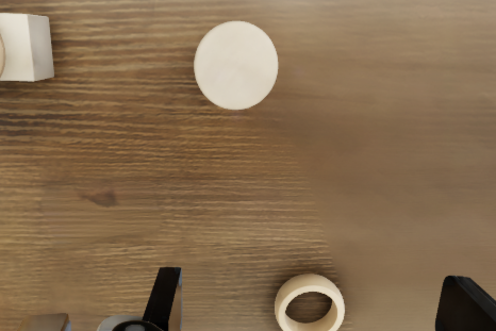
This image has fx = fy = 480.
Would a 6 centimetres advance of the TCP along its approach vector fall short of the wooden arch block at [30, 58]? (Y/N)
Y

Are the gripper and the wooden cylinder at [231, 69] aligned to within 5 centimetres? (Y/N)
N

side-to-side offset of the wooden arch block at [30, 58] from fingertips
Left by 11.9 centimetres

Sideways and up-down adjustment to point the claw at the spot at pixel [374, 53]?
Right by 4.9 centimetres, up by 7.6 centimetres

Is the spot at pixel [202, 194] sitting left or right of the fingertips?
Left

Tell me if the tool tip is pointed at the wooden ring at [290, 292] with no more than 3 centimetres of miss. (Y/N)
N

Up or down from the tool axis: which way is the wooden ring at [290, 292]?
Down

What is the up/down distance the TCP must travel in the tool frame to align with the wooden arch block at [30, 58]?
Up by 7.4 centimetres

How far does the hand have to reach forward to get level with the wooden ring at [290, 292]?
Around 10.0 centimetres

